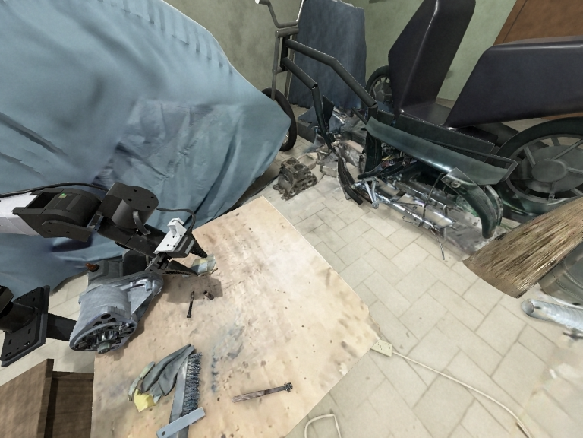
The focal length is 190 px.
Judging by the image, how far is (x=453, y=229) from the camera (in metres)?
1.204

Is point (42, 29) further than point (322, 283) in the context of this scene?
Yes

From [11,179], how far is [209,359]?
1.136 m

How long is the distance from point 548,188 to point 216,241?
63.15 inches

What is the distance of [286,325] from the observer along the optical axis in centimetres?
49.2

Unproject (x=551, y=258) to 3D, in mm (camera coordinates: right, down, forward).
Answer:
(1054, 161, 771)

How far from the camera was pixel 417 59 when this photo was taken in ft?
3.930

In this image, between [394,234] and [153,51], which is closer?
[153,51]

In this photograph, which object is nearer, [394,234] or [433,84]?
[394,234]

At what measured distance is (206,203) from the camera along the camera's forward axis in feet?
4.077

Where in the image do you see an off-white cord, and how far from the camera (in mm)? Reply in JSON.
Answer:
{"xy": [377, 347], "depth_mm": 809}

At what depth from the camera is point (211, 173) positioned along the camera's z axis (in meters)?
1.123

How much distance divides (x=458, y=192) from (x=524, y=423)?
840 mm

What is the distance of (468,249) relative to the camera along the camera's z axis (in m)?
1.104

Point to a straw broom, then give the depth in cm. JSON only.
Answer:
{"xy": [536, 258], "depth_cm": 80.3}

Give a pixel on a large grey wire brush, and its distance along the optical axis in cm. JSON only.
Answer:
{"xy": [185, 386], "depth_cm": 40.8}

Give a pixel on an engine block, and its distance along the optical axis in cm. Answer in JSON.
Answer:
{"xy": [292, 176], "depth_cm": 143.3}

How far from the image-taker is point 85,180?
91.7 cm

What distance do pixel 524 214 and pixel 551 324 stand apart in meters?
0.553

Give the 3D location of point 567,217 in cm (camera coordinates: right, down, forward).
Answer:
(101.8, -0.7, 70.2)

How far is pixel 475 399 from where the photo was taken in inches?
27.89

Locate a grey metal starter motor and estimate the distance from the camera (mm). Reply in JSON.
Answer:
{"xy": [108, 293], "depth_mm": 464}

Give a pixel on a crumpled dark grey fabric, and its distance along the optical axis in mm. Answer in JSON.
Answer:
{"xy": [168, 378], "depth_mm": 421}
